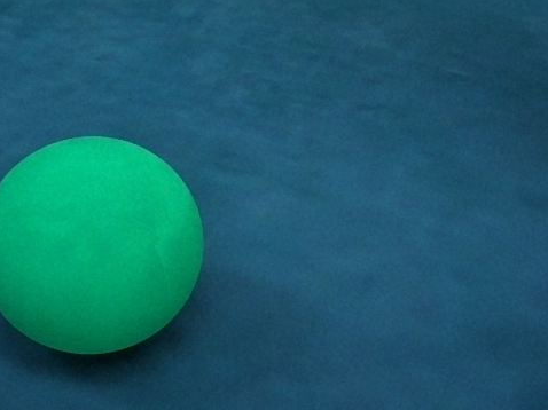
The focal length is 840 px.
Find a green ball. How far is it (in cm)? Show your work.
Pixel: (89, 229)
Edge pixels: (12, 323), (169, 166)
Size in pixels = sqrt((169 - 12)^2 + (323 - 166)^2) = 222 px
Actual size: about 5.2 cm
Depth = focal length * actual size / size in pixels = 840 * 5.2 / 222 = 19.7 cm
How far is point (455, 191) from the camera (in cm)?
29.0
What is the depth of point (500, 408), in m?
0.220
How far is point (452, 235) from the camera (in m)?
0.272
